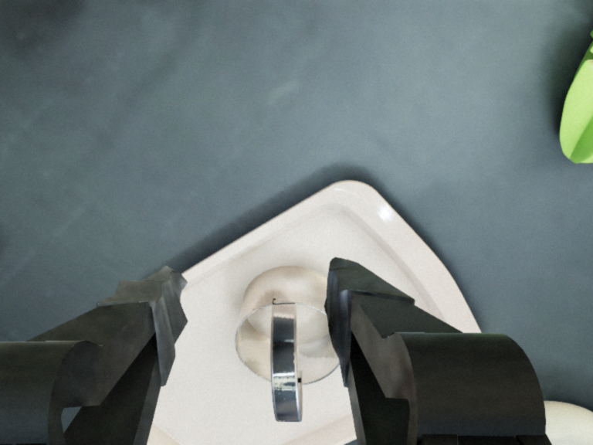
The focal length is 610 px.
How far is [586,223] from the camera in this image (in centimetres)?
31.1

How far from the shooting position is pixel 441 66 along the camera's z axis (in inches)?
10.85

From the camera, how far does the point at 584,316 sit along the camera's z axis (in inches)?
13.32

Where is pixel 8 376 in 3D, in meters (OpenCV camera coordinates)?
(-0.044, 0.024, 0.092)

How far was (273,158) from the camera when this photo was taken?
30.0 centimetres

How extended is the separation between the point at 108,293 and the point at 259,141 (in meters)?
0.13

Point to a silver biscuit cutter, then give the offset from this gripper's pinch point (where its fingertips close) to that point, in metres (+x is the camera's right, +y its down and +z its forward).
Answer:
(264, 355), offset (-0.007, 0.057, 0.167)

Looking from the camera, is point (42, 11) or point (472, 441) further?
point (42, 11)

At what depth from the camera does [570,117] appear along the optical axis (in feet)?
0.85

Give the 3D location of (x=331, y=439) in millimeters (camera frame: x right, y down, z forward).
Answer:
(21, 133, 377)

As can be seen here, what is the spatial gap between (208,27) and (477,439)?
0.23 m

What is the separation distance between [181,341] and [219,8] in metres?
0.19

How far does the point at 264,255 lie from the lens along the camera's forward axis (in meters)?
0.32

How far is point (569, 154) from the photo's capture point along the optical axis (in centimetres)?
27.6

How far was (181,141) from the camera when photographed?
0.30 meters

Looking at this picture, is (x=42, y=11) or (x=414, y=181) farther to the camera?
(x=414, y=181)

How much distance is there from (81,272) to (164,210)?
0.211ft

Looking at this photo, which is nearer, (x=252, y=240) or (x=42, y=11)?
(x=42, y=11)
